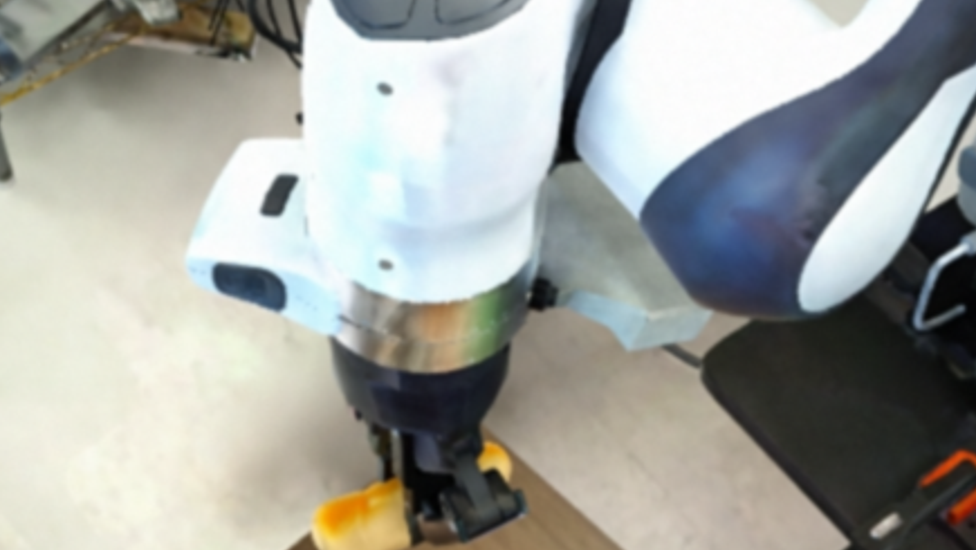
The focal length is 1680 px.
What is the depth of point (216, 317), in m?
1.873
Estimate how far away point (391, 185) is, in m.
0.544
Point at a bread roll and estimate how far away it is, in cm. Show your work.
Pixel: (373, 526)
Edge pixels: (316, 543), (403, 512)
Size in the image = sqrt((403 - 316)**2 + (543 - 512)**2) = 92 px
Physical size ~ 4.2 cm
Distance from the camera = focal length * physical size / size in the image = 1680 * 4.2 / 92 = 76.7 cm
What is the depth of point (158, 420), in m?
1.788
